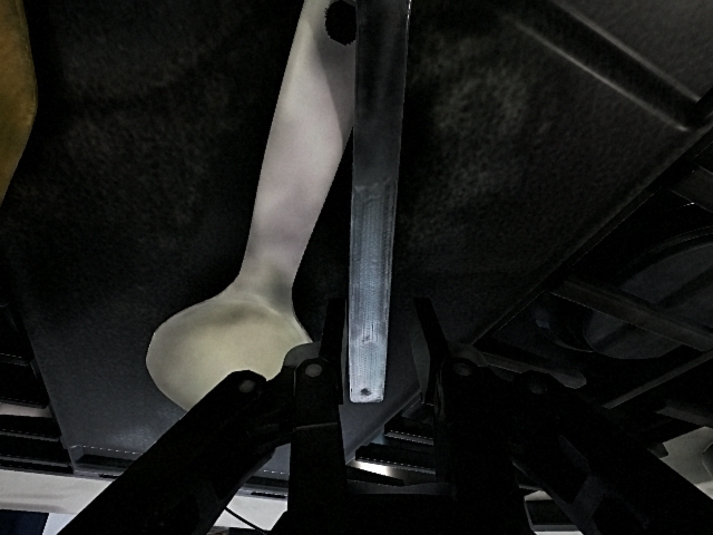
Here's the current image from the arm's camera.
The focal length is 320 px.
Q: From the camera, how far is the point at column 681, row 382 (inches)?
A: around 11.0 in
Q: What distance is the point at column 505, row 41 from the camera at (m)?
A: around 0.092 m
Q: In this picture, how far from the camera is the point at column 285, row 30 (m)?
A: around 0.090 m
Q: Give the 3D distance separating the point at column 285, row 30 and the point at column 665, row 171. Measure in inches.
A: around 5.7 in
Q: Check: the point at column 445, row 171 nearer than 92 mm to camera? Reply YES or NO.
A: NO
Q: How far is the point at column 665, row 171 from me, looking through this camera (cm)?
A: around 12.2 cm
